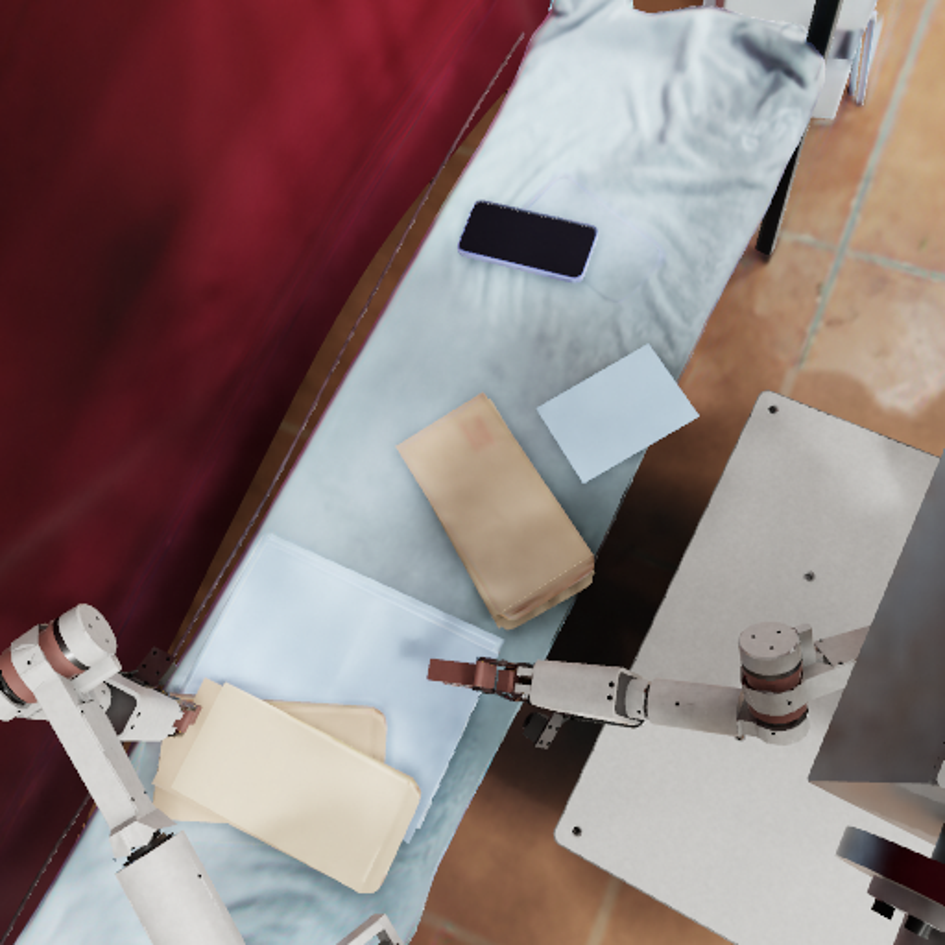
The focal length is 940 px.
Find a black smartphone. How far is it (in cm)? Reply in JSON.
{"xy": [521, 237], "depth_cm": 114.5}
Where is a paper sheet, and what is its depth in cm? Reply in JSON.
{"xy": [652, 403], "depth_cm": 106.6}
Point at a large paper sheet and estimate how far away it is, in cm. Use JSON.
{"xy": [268, 626], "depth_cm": 104.9}
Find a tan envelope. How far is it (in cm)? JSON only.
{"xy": [250, 776], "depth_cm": 98.6}
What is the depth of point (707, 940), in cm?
128.6
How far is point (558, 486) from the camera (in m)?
1.057
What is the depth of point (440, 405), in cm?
110.9
